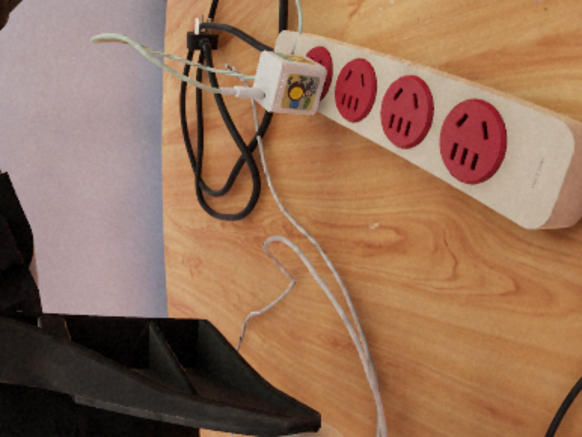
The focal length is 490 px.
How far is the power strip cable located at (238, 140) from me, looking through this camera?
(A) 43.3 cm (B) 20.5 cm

A

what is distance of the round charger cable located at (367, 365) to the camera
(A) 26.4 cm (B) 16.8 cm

A

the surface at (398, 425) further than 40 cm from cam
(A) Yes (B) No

B

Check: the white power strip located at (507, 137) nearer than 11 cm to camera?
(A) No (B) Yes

A

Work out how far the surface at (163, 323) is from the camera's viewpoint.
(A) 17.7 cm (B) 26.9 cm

A

